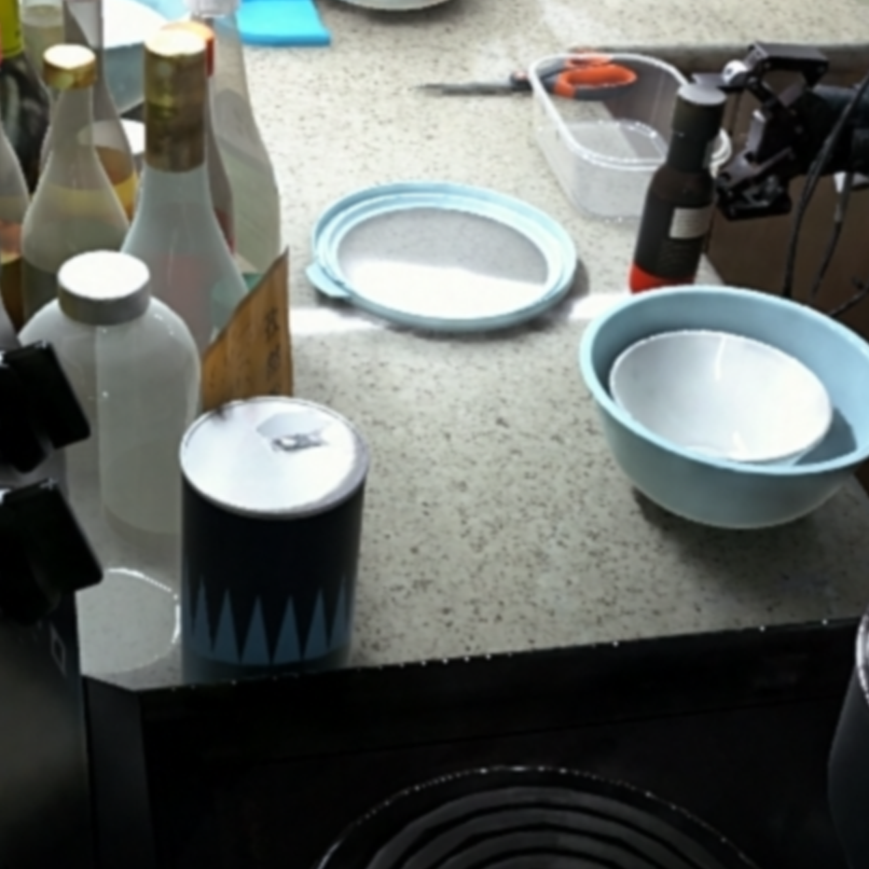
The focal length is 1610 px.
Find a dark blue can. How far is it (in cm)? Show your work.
Location: (244, 462)
Opposite edges: (181, 540), (359, 538)
Span in pixels = sqrt((359 - 181)^2 + (540 - 538)^2) = 178 px
True span ≈ 8.2 cm
Distance from the camera = focal length * true span / span in pixels = 1610 * 8.2 / 178 = 74.2 cm
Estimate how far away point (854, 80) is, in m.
1.601
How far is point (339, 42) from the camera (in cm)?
145.6
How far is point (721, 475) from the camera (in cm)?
86.3
